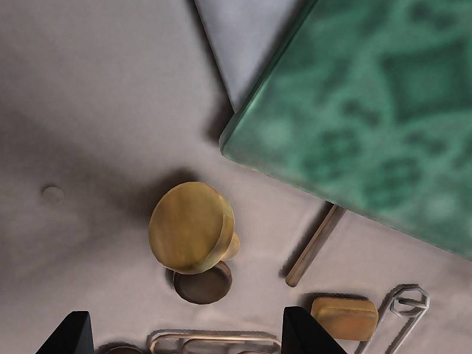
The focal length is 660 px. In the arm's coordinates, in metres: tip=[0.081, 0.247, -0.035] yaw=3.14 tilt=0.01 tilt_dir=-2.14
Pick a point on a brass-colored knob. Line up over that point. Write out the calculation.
Brass-colored knob: at (196, 242)
Going straight down, the gripper lands at: (184, 272)
Error right in the picture ≈ 0.002 m
Error up in the picture ≈ 0.005 m
Picture right, in the arm's axes = (cos(yaw), sin(yaw)) = (cos(3.14), sin(3.14)) = (-1.000, 0.002)
Picture up, in the arm's axes = (-sin(yaw), cos(yaw)) = (-0.002, -1.000)
Move = error right * picture right + error up * picture up = 0.002 * (-1.000, 0.002) + 0.005 * (-0.002, -1.000) = (-0.002, -0.005) m
Target = tip + move = (0.081, 0.247) + (-0.002, -0.005) = (0.079, 0.242) m
Length of the move = sqrt((-0.002)^2 + (-0.005)^2) = 0.005 m
Already lined up (within 0.02 m)? 0.005 < 0.02, so yes
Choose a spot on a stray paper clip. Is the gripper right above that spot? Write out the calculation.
Stray paper clip: at (209, 339)
Going straight down, the gripper lands at: (184, 272)
Error right in the picture ≈ 0.005 m
Error up in the picture ≈ -0.032 m
Picture right, in the arm's axes = (cos(yaw), sin(yaw)) = (cos(3.14), sin(3.14)) = (-1.000, 0.002)
Picture up, in the arm's axes = (-sin(yaw), cos(yaw)) = (-0.002, -1.000)
Move = error right * picture right + error up * picture up = 0.005 * (-1.000, 0.002) + (-0.032) * (-0.002, -1.000) = (-0.005, 0.032) m
Target = tip + move = (0.081, 0.247) + (-0.005, 0.032) = (0.076, 0.279) m
Length of the move = sqrt((-0.005)^2 + 0.032^2) = 0.032 m
Lined up (within 0.02 m)? 0.032 >= 0.02, so no
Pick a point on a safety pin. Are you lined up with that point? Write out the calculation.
Safety pin: at (399, 292)
Going straight down, the gripper lands at: (184, 272)
Error right in the picture ≈ 0.047 m
Error up in the picture ≈ -0.021 m
Picture right, in the arm's axes = (cos(yaw), sin(yaw)) = (cos(3.14), sin(3.14)) = (-1.000, 0.002)
Picture up, in the arm's axes = (-sin(yaw), cos(yaw)) = (-0.002, -1.000)
Move = error right * picture right + error up * picture up = 0.047 * (-1.000, 0.002) + (-0.021) * (-0.002, -1.000) = (-0.047, 0.021) m
Target = tip + move = (0.081, 0.247) + (-0.047, 0.021) = (0.034, 0.268) m
Length of the move = sqrt((-0.047)^2 + 0.021^2) = 0.051 m
Lined up (within 0.02 m)? 0.051 >= 0.02, so no
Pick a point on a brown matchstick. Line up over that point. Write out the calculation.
Brown matchstick: at (299, 273)
Going straight down, the gripper lands at: (184, 272)
Error right in the picture ≈ 0.024 m
Error up in the picture ≈ -0.013 m
Picture right, in the arm's axes = (cos(yaw), sin(yaw)) = (cos(3.14), sin(3.14)) = (-1.000, 0.002)
Picture up, in the arm's axes = (-sin(yaw), cos(yaw)) = (-0.002, -1.000)
Move = error right * picture right + error up * picture up = 0.024 * (-1.000, 0.002) + (-0.013) * (-0.002, -1.000) = (-0.024, 0.013) m
Target = tip + move = (0.081, 0.247) + (-0.024, 0.013) = (0.057, 0.260) m
Length of the move = sqrt((-0.024)^2 + 0.013^2) = 0.027 m
Already lined up (within 0.02 m)? 0.027 >= 0.02, so no
